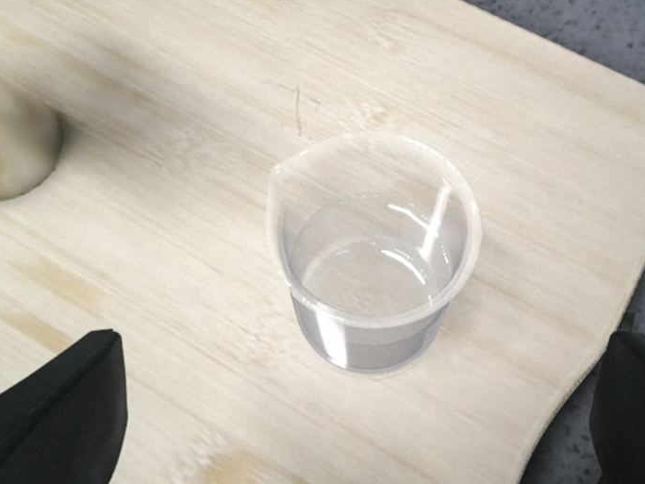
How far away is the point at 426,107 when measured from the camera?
0.784 feet

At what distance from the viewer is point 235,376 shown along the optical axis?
204 mm

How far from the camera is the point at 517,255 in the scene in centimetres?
21.6

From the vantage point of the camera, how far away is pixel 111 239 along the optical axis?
223 millimetres

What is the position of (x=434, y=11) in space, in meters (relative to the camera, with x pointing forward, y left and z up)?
(0.255, -0.041, 0.085)

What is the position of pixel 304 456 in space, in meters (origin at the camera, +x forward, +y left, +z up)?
(0.195, 0.005, -0.059)

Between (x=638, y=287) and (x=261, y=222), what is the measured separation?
0.129 metres

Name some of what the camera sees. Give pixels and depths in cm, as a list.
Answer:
- clear beaker (366, 234): 18.6 cm

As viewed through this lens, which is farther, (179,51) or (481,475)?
(179,51)

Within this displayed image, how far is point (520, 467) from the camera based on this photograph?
19.1 cm

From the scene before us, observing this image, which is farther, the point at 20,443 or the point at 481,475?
the point at 481,475

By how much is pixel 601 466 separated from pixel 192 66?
0.622ft

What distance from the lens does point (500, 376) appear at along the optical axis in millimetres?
201

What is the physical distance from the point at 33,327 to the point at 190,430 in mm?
57

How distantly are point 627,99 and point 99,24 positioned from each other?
0.191 m

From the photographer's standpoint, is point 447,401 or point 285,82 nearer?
point 447,401

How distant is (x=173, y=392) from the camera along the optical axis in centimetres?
20.3

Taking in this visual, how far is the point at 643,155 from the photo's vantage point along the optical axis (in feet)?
0.750
